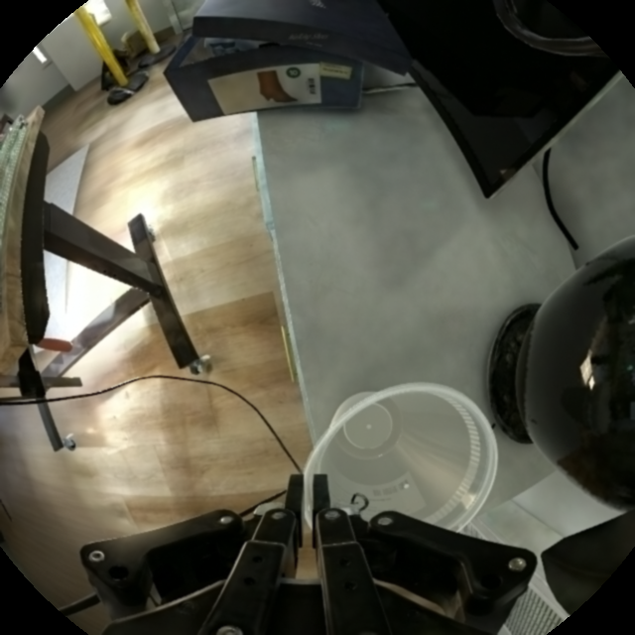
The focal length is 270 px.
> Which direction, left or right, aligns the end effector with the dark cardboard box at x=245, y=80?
left
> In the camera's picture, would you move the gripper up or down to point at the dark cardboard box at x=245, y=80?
up
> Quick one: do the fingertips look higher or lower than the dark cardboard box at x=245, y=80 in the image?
lower
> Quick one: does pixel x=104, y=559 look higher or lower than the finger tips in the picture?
lower
